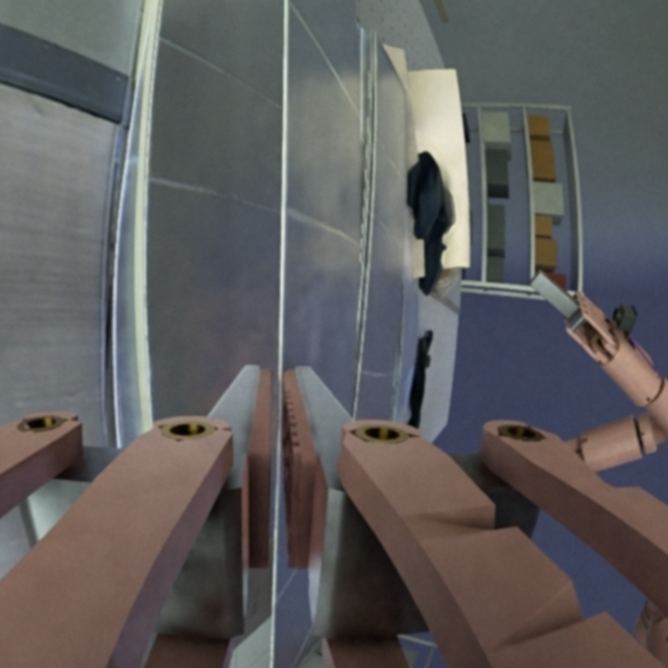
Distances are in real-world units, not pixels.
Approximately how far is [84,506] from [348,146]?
0.534 feet

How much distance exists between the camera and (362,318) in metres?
0.29

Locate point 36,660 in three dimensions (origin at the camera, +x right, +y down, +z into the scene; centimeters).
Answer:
(-1.2, 1.4, 1.0)

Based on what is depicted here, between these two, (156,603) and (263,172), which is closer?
(156,603)

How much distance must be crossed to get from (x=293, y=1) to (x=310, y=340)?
0.10 metres

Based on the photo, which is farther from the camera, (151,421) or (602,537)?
(151,421)

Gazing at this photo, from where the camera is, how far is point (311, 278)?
12.0 centimetres

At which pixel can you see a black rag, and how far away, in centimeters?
(433, 227), 51.3 centimeters

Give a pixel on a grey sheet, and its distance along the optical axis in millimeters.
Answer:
(318,10), 116 millimeters

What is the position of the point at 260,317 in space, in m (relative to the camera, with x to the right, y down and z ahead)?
(-0.037, -0.008, 0.209)

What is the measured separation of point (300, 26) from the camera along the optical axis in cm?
10.0

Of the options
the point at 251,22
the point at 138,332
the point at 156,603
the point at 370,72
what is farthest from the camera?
the point at 370,72

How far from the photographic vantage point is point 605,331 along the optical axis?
1.390 ft

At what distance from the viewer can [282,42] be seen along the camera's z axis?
210 mm

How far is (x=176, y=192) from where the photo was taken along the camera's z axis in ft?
0.49

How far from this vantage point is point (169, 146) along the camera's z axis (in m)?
0.14

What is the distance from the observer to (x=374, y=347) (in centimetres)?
31.5

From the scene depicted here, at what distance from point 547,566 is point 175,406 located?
155 mm

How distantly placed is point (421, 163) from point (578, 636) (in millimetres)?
496
